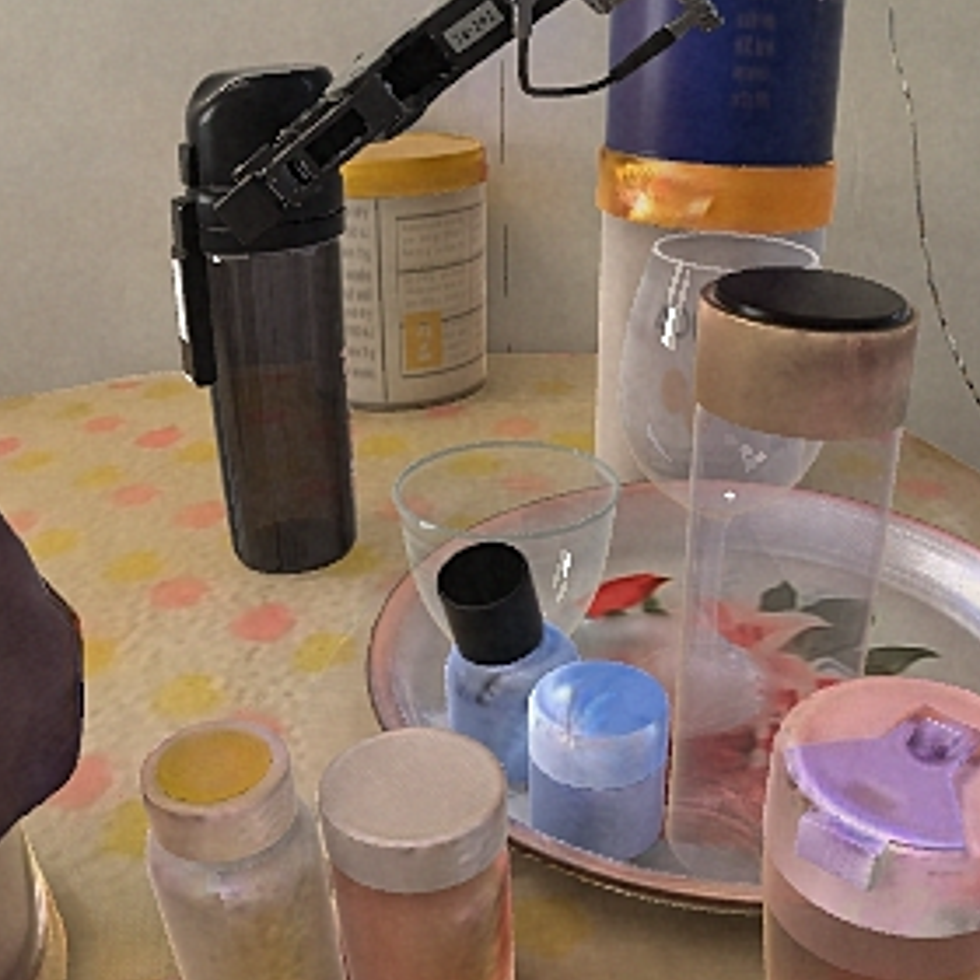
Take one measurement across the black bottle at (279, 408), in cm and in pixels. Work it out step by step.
Actual size ≈ 6.8 cm
Endpoints: (213, 412), (349, 404)
Size in pixels = sqrt((349 - 213)^2 + (412 - 404)^2) = 136 px
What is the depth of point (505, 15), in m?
0.369
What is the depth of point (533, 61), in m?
0.775
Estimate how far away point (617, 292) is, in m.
0.617
